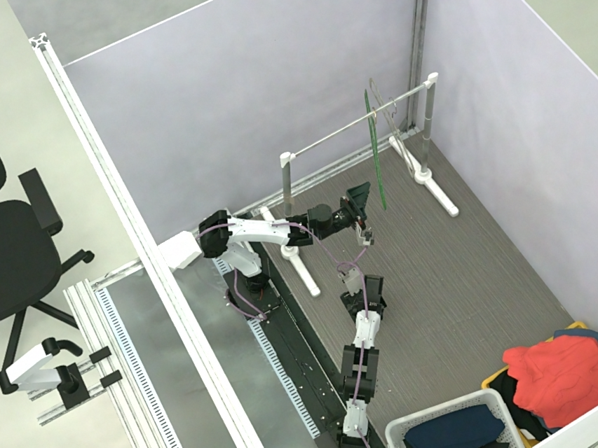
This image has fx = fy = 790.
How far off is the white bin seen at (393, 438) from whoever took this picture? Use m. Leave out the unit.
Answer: 2.23
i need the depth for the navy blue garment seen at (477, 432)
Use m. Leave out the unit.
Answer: 2.22
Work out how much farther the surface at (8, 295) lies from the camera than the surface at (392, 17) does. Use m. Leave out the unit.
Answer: 0.59
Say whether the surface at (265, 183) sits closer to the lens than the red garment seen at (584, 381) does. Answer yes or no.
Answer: No.
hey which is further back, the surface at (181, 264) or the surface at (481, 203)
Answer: surface at (481, 203)
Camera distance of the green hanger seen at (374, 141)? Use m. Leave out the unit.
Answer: 2.31
